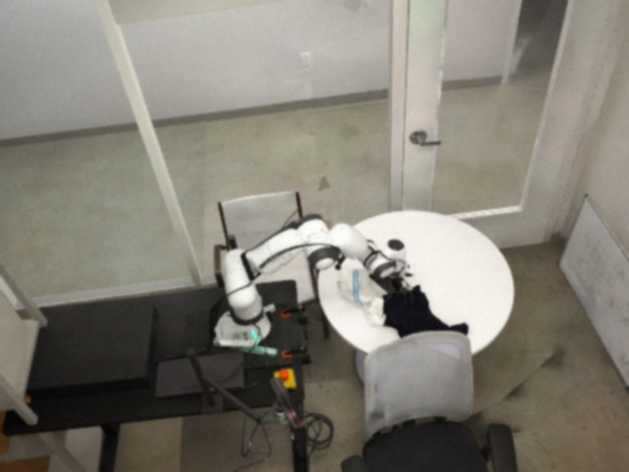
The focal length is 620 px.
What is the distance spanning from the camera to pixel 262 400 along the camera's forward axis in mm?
2408

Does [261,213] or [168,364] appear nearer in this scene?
[168,364]

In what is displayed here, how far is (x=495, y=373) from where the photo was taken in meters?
3.302

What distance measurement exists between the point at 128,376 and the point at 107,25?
56.30 inches

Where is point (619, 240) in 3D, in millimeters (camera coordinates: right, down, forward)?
(1551, 22, 3143)

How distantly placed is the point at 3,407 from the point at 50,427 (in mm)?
192

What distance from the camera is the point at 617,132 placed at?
3028 millimetres

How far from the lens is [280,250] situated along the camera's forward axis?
2.196 metres

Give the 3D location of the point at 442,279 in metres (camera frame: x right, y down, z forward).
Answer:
(0.594, 0.202, 2.861)

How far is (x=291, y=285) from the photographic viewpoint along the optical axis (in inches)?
109.27

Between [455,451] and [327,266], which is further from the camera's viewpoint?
[455,451]

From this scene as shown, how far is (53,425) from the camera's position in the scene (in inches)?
94.65

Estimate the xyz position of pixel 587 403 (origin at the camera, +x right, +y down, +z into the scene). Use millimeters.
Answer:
(1390, 853, 3146)

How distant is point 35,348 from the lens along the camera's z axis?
2.522 metres

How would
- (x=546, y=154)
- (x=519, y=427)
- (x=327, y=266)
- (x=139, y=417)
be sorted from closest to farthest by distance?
(x=327, y=266), (x=139, y=417), (x=519, y=427), (x=546, y=154)

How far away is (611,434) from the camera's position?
303.0cm

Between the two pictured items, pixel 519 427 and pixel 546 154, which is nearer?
pixel 519 427

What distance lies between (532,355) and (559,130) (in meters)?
1.208

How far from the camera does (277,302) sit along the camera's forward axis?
2718 mm

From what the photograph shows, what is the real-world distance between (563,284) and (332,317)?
5.422 ft

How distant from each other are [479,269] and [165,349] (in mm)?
1461

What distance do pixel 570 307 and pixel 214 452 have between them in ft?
6.986

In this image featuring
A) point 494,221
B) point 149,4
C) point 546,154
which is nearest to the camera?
point 149,4
